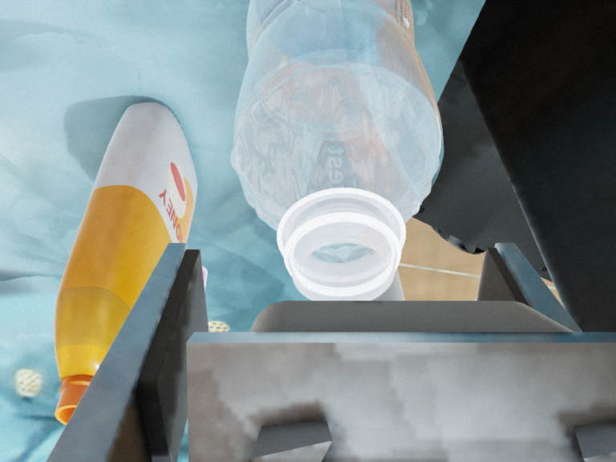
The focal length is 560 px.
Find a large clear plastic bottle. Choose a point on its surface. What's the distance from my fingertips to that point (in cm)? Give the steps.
Where the fingertips would meet: pixel (340, 290), depth ≈ 12.8 cm
Large clear plastic bottle: pixel (342, 134), depth ≈ 17.2 cm
Forward = object depth - fingertip depth = 17.2 - 12.8 = 4.4 cm
Right of the fingertips ≈ 0.3 cm
Down from the fingertips ≈ -4.3 cm
Total distance = √(forward² + right² + down²) = √(4.4² + 0.3² + (-4.3)²) = 6.2 cm
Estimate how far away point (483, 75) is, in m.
0.470
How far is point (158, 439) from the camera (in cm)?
9.3
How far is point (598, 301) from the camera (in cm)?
28.9
